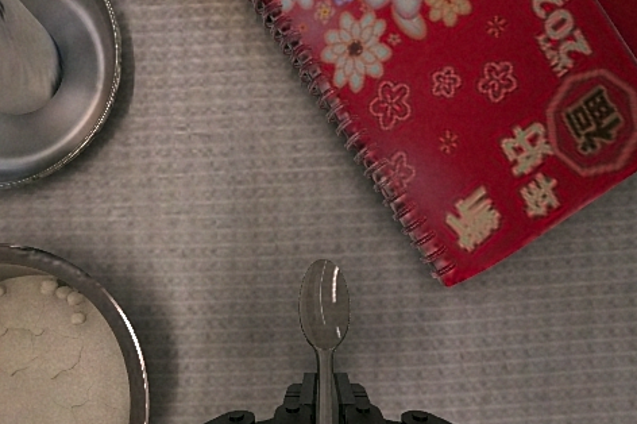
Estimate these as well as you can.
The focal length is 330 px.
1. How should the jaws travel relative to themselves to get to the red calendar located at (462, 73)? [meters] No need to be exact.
0.07 metres to the right, then 0.16 metres up, then 0.02 metres forward
